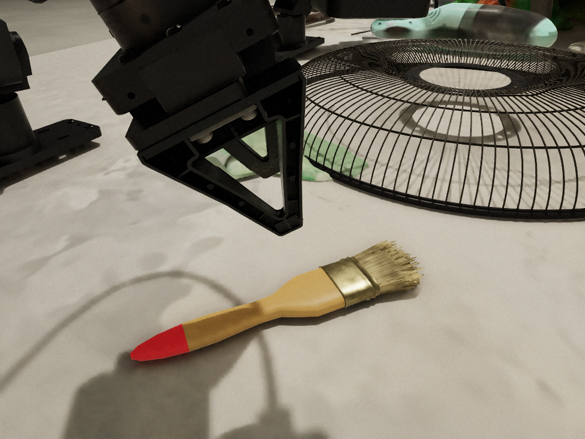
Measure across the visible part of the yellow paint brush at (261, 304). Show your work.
True size: about 18.7 cm
Endpoints: (152, 337), (415, 259)
Size in pixels = sqrt((415 - 152)^2 + (337 - 259)^2) = 274 px
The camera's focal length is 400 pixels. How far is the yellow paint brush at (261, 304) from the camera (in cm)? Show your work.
Distance = focal length * true size / size in pixels = 400 * 18.7 / 274 = 27.3 cm
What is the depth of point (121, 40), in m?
0.15
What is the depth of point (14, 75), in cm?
39.0
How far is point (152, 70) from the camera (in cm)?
13.1
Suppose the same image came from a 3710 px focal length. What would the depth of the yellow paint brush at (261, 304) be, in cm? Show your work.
Distance = focal length * true size / size in pixels = 3710 * 18.7 / 274 = 253.2 cm
